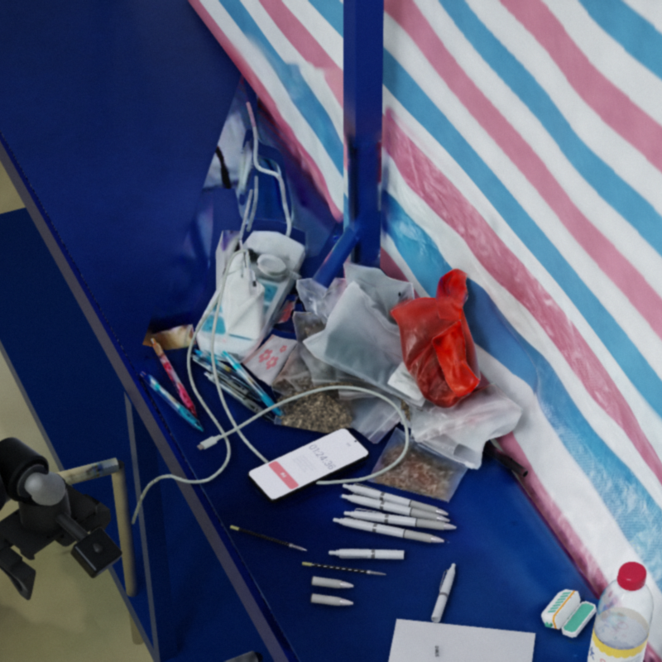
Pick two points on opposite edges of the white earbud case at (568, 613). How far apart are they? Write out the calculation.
Actual size ≈ 5.3 cm
Opposite edges: (551, 600), (584, 626)
Size in the image = √((584 − 551)² + (626 − 600)²) = 42 px
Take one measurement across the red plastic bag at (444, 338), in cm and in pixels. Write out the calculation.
Actual size ≈ 10.1 cm
Opposite edges: (400, 344), (471, 335)
Size in the image = √((471 − 400)² + (344 − 335)²) = 72 px
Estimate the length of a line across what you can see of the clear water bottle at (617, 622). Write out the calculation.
Actual size ≈ 6.3 cm
Opposite edges: (595, 618), (649, 628)
Size in the image = √((649 − 595)² + (628 − 618)²) = 55 px
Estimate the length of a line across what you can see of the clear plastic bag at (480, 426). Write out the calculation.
Actual size ≈ 14.4 cm
Opposite edges: (414, 440), (518, 419)
Size in the image = √((518 − 414)² + (440 − 419)²) = 106 px
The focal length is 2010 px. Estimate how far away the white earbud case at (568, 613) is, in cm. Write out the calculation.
Distance from the camera = focal length × actual size / size in the image = 2010 × 5.3 / 42 = 253.6 cm
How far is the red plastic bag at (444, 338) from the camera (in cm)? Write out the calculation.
Distance from the camera = focal length × actual size / size in the image = 2010 × 10.1 / 72 = 282.0 cm
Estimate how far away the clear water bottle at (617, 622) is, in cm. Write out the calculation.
Distance from the camera = focal length × actual size / size in the image = 2010 × 6.3 / 55 = 230.2 cm
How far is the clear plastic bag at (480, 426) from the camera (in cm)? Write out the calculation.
Distance from the camera = focal length × actual size / size in the image = 2010 × 14.4 / 106 = 273.1 cm
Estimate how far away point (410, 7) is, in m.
2.705
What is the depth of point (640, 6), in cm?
208.8
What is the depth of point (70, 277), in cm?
303.2
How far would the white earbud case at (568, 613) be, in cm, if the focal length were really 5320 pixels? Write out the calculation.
Distance from the camera = focal length × actual size / size in the image = 5320 × 5.3 / 42 = 671.3 cm
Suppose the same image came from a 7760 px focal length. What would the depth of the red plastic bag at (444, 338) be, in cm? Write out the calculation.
Distance from the camera = focal length × actual size / size in the image = 7760 × 10.1 / 72 = 1088.6 cm
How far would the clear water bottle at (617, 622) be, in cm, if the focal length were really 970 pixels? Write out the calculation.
Distance from the camera = focal length × actual size / size in the image = 970 × 6.3 / 55 = 111.1 cm
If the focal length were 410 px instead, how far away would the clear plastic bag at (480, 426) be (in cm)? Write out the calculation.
Distance from the camera = focal length × actual size / size in the image = 410 × 14.4 / 106 = 55.7 cm
